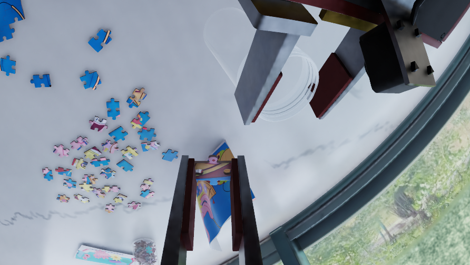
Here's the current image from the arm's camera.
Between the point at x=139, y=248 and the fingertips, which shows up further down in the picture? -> The point at x=139, y=248.
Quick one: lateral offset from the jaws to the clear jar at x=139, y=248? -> 15 centimetres left.
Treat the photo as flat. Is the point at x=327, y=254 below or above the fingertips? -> Below.
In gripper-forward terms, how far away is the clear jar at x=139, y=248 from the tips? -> 9 centimetres.
